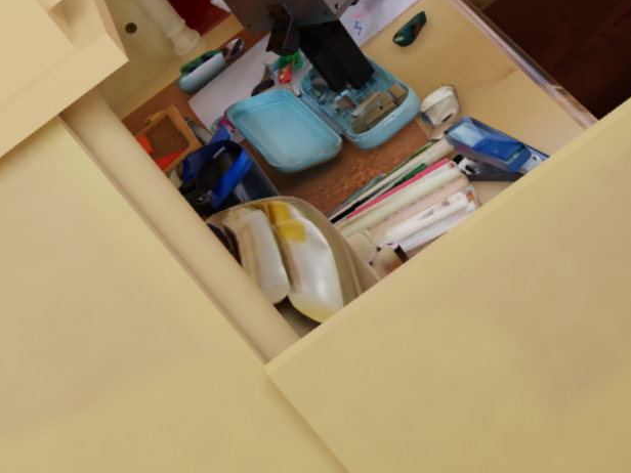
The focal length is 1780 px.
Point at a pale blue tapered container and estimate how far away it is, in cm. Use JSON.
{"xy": [204, 62], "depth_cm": 210.4}
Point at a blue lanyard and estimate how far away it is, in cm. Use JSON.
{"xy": [211, 199], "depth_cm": 169.1}
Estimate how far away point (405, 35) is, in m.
1.853
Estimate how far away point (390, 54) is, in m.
1.869
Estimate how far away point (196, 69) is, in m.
2.105
